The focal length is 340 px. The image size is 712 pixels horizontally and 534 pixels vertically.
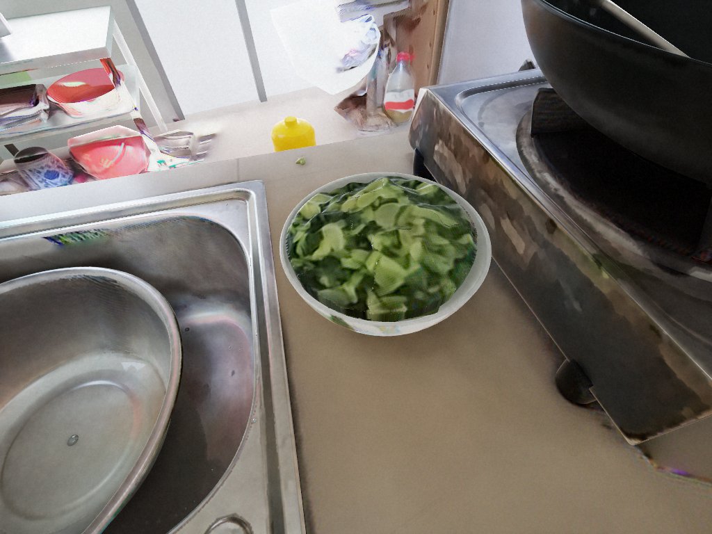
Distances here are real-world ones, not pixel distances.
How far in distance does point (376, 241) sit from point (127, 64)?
1966 millimetres

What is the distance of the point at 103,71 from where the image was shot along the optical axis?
135.5cm

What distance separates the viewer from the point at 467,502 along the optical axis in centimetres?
21.2

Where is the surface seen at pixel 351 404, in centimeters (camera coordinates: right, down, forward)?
(-0.3, 10.1, 25.1)

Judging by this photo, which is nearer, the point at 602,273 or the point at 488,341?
the point at 602,273

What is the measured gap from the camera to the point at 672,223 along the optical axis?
0.20m

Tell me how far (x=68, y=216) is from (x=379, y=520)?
0.45 meters

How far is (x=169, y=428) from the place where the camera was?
41.2 centimetres

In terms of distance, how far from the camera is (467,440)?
0.767 ft

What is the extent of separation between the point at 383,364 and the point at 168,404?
0.20 m

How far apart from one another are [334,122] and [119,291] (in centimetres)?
164.9

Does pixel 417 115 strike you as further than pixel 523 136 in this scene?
Yes

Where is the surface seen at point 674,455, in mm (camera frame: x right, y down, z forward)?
(210, 124, 224)

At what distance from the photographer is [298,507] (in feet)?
0.69

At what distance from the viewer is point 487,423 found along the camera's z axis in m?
0.24

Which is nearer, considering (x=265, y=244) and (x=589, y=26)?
(x=589, y=26)

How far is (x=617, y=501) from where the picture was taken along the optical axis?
21.0cm
